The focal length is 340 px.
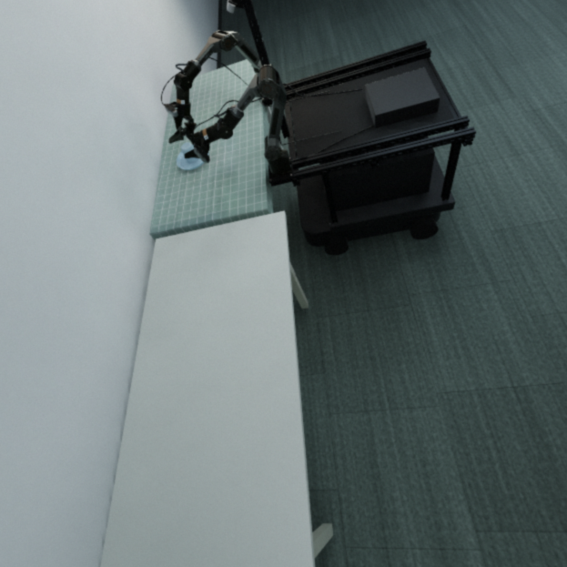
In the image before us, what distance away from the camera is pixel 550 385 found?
156.9cm

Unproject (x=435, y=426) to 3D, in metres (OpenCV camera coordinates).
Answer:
(0.662, 0.623, 1.599)

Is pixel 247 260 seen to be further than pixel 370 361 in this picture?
No

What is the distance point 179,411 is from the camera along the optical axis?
43.87 inches

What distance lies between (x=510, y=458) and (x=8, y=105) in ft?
7.117

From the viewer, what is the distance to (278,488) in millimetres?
956

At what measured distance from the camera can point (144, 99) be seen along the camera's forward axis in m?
1.699

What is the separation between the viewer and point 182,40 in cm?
246.0

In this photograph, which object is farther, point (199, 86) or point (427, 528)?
point (199, 86)

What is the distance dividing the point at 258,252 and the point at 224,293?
208mm

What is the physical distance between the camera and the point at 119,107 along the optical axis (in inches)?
57.37

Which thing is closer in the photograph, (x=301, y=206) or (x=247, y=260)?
(x=247, y=260)

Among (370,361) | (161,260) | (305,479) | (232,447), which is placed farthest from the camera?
(370,361)

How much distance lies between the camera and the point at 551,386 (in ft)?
5.137

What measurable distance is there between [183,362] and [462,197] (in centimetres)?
184.6

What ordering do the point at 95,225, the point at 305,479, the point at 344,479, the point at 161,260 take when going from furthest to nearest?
the point at 344,479, the point at 161,260, the point at 95,225, the point at 305,479

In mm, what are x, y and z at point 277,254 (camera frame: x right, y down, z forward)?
(-29, -115, 1297)

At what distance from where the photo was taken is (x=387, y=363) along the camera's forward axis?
1761 millimetres

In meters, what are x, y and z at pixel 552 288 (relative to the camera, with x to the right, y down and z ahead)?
(1.287, 0.019, 1.735)

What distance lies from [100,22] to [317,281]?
1679 mm

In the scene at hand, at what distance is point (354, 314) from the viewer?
6.273ft

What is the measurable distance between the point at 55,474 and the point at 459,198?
225.7cm

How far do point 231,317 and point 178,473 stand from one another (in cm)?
49.8
